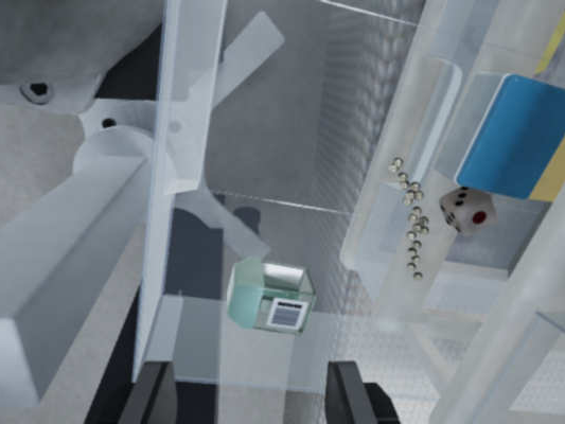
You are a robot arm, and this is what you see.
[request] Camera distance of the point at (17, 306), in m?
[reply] The point at (17, 306) sits about 0.215 m away.
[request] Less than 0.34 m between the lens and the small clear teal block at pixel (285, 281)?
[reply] yep
